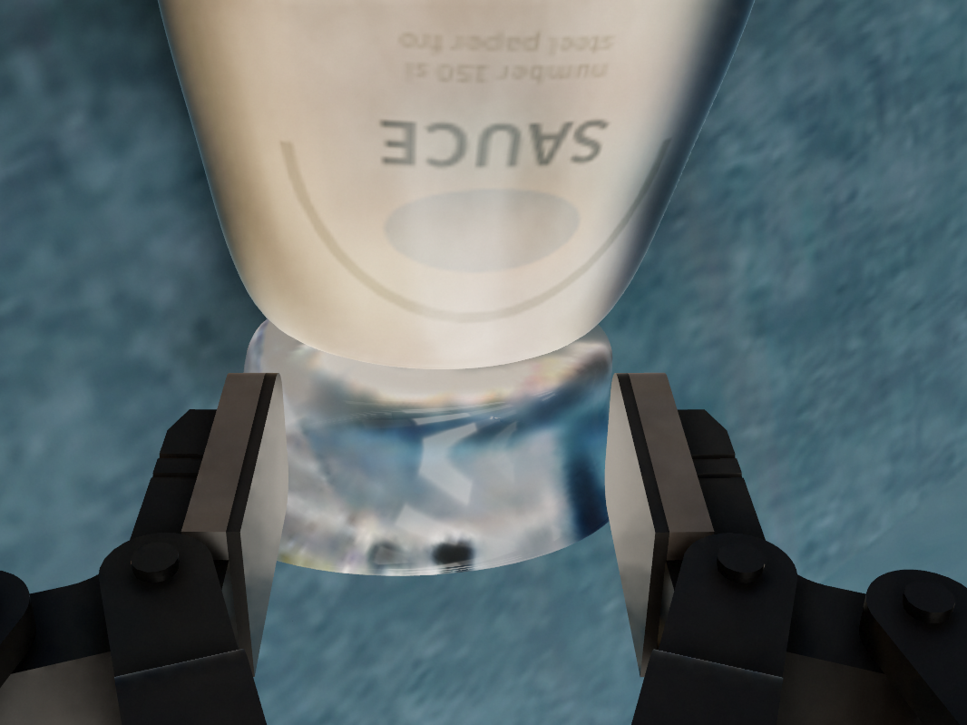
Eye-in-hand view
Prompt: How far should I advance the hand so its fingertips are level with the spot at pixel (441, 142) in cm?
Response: 2.6 centimetres.

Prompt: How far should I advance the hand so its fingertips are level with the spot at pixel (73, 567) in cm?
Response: 5.9 centimetres.

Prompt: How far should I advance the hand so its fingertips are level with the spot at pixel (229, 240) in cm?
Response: 3.6 centimetres.

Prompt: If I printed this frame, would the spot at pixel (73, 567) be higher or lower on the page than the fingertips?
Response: Lower.

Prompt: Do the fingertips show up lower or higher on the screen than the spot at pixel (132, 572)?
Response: Higher.

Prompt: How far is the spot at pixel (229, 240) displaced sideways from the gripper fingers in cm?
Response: Left 3.4 centimetres.

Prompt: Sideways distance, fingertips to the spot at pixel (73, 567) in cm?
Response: Left 7.5 centimetres.

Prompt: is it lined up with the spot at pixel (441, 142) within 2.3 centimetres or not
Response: No.

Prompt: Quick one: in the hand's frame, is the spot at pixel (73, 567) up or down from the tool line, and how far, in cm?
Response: Down 7.1 centimetres.

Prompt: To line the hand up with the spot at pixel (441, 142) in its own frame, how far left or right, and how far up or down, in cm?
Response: Left 0.1 centimetres, up 3.4 centimetres.

